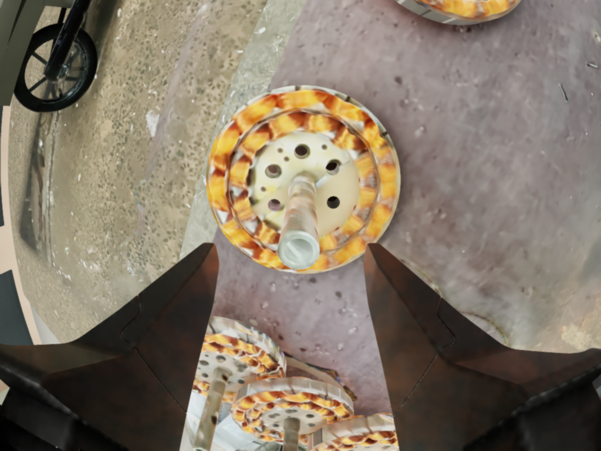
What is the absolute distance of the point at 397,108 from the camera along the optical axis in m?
0.179

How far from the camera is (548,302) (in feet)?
0.576

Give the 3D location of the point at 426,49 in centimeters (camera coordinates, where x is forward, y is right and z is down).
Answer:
(16.0, 8.6, -12.0)

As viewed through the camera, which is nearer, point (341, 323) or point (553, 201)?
point (553, 201)

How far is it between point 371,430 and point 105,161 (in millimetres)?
1929

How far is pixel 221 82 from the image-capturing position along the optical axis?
116.1cm

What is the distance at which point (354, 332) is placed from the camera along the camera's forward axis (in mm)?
238

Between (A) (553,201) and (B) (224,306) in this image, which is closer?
(A) (553,201)

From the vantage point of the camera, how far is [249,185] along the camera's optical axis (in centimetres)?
17.8

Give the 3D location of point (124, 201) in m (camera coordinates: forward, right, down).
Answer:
(1.541, -1.077, -0.145)

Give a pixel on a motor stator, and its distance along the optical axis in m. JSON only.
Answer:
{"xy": [273, 242], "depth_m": 0.188}

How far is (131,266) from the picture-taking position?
1679mm

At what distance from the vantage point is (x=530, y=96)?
144 mm

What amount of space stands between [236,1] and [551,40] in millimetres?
1350

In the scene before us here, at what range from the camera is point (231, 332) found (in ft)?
0.740

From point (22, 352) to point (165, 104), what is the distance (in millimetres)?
1535

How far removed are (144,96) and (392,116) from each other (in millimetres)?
1568
